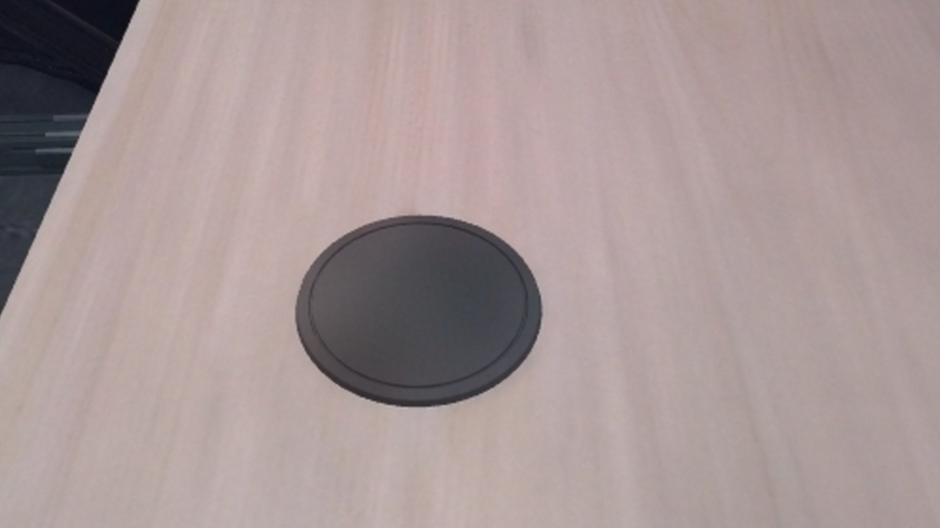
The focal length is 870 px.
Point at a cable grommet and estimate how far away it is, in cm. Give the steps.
Pixel: (411, 337)
Edges: (295, 311), (542, 311)
Span in the image = 542 − 295 = 247 px
Physical span ≈ 4.9 cm
Distance = focal length × physical span ÷ span in the image = 870 × 4.9 ÷ 247 = 17.3 cm
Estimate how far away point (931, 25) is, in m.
0.23
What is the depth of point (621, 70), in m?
0.22
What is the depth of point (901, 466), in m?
0.15
